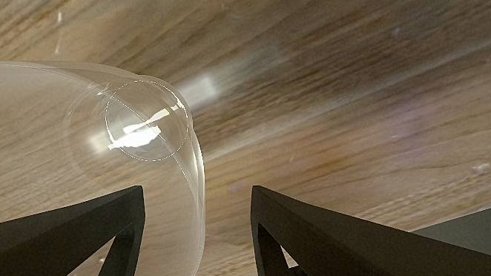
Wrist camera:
how much do we shift the wrist sideways to center the fingers on pixel column 264, row 106
Reply in plain English. 3.8 centimeters right, roughly.
Which way is pixel column 268, row 176, left or right of the gripper jaws? Reply in plain English. My answer: right.
Along the approach vector, what's the offset from the TCP to pixel column 264, row 106? Reply in plain English. Still 8.1 centimeters.
